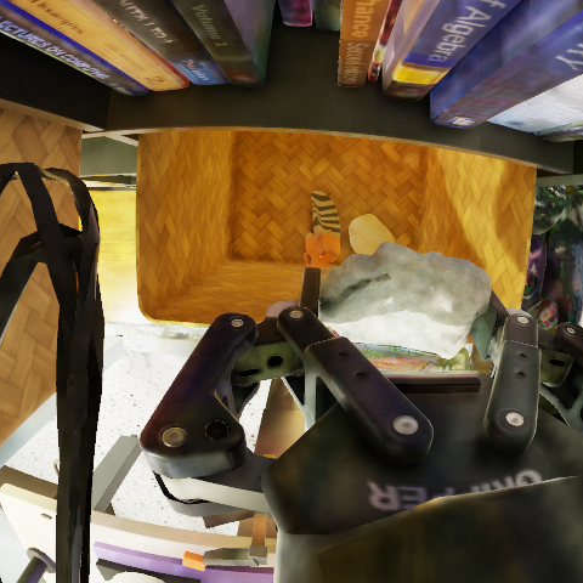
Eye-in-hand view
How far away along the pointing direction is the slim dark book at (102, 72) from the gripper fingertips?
Roughly 3.8 centimeters.
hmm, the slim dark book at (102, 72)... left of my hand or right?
That's left.
